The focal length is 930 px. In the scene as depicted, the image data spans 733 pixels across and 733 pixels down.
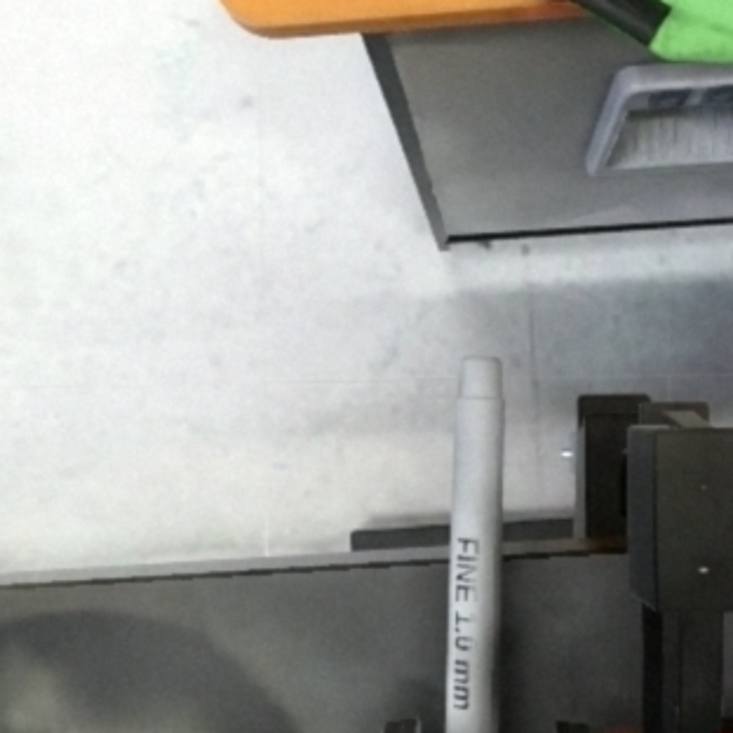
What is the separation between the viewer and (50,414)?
0.972 m

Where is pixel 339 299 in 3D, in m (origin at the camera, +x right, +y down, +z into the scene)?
(-0.021, -0.065, 0.938)

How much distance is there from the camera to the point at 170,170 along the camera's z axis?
0.969 meters

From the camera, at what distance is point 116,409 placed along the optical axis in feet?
3.159

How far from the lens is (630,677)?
20.3 centimetres

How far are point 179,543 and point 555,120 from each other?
59.5 cm

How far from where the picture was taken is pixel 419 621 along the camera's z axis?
0.210m

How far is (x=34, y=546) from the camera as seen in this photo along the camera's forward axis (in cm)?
96.6

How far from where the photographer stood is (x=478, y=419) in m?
0.200

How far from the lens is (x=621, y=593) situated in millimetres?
204

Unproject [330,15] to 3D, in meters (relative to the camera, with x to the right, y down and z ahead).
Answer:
(-0.011, -0.129, 0.358)
